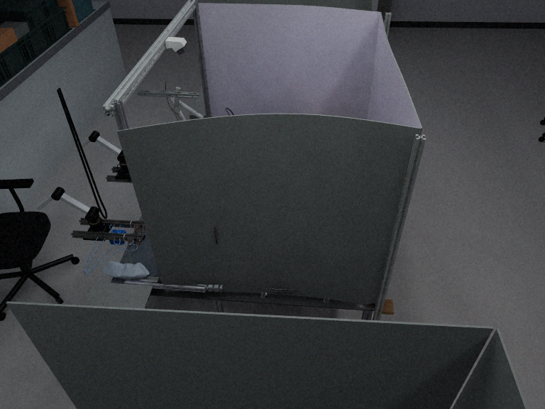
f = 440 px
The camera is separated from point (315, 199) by 6.0 ft.
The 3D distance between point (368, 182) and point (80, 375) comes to 3.8 ft.
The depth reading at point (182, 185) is 5.9 ft.
